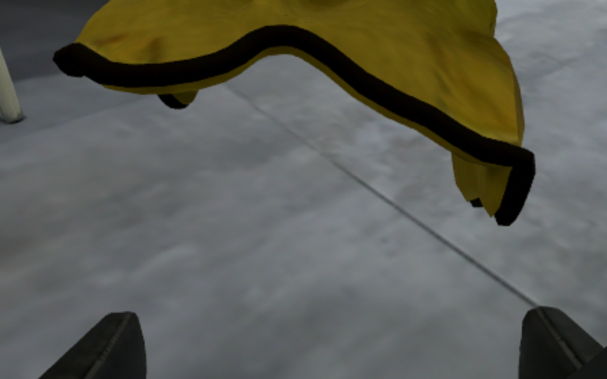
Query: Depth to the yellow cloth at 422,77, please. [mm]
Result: Approx. 167 millimeters.
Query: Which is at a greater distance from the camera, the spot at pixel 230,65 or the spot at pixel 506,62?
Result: The spot at pixel 506,62.
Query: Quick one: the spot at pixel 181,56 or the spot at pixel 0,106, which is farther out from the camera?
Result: The spot at pixel 0,106.
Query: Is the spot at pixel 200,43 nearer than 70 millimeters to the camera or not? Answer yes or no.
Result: No.
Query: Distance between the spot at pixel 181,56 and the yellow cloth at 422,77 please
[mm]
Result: Approx. 65 millimeters.
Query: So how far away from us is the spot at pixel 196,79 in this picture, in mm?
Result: Approx. 151 millimeters.
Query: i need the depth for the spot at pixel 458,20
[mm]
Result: Approx. 209 millimeters.
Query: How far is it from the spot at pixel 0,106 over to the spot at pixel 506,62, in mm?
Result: Approx. 503 millimeters.
